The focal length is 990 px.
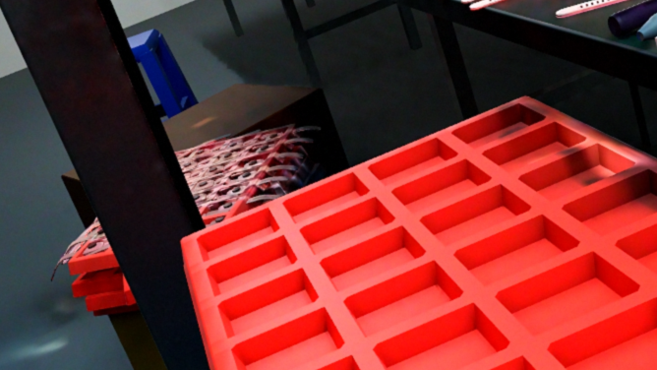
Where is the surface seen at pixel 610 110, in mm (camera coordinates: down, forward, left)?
(-201, 2722, -765)

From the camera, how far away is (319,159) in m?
2.56

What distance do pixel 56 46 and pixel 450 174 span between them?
0.52m

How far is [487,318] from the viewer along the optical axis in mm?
562

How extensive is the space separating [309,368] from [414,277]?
10.8cm

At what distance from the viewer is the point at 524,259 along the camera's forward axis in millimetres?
639

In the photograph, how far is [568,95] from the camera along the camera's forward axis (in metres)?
2.33

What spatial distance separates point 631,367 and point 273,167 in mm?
1473

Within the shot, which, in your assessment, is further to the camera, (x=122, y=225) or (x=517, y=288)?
(x=122, y=225)

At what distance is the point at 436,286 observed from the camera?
0.65 meters

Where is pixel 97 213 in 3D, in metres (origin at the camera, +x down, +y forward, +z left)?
(0.033, 1.154, 0.271)

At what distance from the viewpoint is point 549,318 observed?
56.8 centimetres

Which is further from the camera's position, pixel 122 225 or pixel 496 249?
pixel 122 225

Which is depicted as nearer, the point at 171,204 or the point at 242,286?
the point at 242,286

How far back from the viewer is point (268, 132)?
84.91 inches

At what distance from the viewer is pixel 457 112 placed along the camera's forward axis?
229.2 cm

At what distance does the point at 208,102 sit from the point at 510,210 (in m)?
2.15

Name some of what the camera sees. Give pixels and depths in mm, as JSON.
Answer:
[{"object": "tray", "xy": [98, 299], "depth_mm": 1832}]
